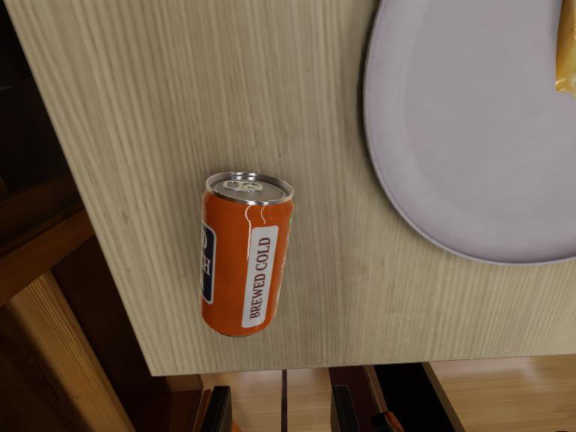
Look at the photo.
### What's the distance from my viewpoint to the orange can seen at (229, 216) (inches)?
Roughly 6.2 inches.

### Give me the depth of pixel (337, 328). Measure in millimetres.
Close to 266 millimetres.

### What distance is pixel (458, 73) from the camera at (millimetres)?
177 millimetres or so.

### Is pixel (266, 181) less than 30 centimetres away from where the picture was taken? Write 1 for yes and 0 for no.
1

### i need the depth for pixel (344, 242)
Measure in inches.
Close to 9.0 inches.

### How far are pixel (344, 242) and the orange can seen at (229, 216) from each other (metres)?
Somewhere around 0.108 metres.

